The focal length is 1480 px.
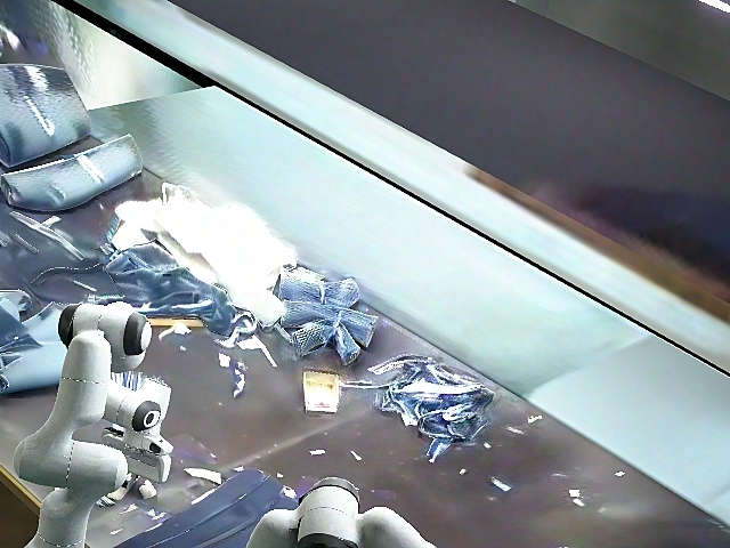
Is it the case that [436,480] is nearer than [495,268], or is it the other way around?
[436,480]

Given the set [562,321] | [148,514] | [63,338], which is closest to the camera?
[63,338]

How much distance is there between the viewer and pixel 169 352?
4520mm

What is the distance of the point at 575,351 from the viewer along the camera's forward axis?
5.007 metres

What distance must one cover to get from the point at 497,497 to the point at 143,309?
4.227ft

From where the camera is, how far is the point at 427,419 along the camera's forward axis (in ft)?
14.613

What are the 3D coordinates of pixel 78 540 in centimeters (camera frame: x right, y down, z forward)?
(-66.6, 61.9, 343.0)

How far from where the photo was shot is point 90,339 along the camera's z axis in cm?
335.0

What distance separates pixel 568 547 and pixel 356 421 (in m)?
0.741

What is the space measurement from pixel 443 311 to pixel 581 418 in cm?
67.8

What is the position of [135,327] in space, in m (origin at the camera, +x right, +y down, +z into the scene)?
(-0.532, 0.123, 3.414)

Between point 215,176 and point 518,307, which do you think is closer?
point 518,307

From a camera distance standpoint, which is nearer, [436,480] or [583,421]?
[436,480]

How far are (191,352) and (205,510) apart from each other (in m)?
0.791

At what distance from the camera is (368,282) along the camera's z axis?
5.137 m

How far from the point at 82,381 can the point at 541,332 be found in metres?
2.141

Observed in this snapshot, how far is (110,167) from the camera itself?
5.395 metres

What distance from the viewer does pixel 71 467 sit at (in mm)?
3316

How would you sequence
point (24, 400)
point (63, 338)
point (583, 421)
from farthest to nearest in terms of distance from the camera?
point (583, 421) > point (24, 400) > point (63, 338)

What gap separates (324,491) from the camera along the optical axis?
2878 mm

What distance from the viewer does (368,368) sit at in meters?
4.671

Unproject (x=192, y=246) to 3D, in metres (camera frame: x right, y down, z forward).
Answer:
(-0.595, -0.096, 5.086)

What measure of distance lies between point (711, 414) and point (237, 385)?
1564 millimetres
